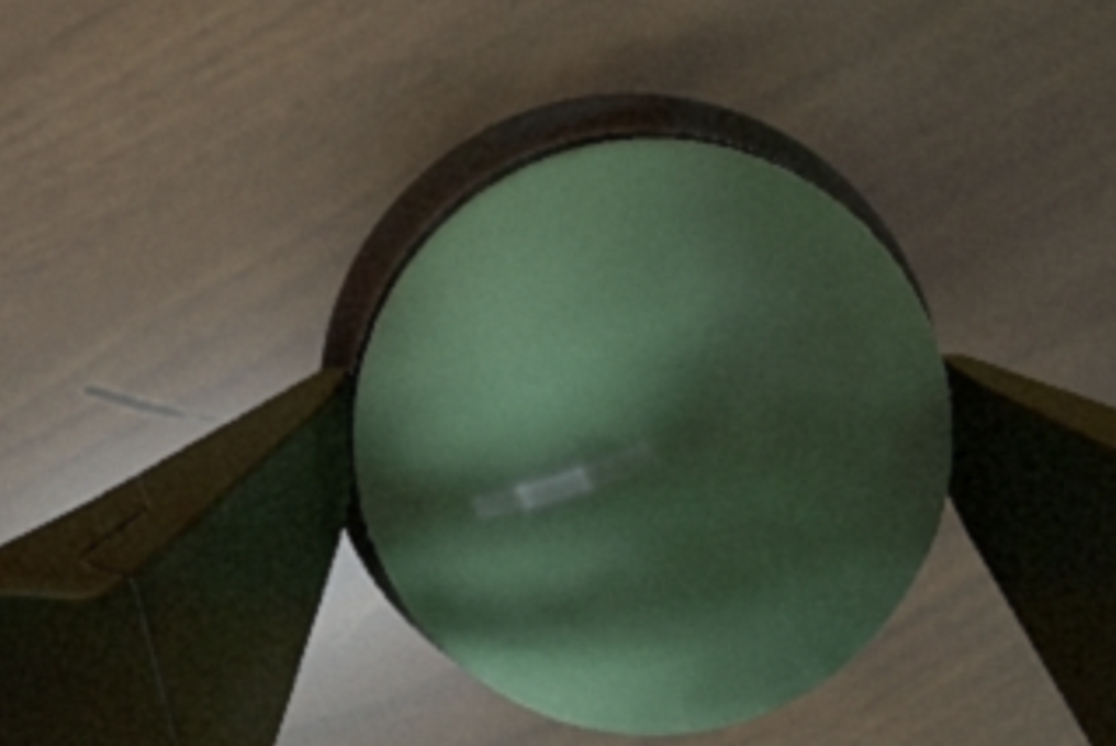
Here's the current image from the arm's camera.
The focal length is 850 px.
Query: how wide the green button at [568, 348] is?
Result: About 6.8 centimetres.
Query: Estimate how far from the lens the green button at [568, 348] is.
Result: About 9.0 centimetres.
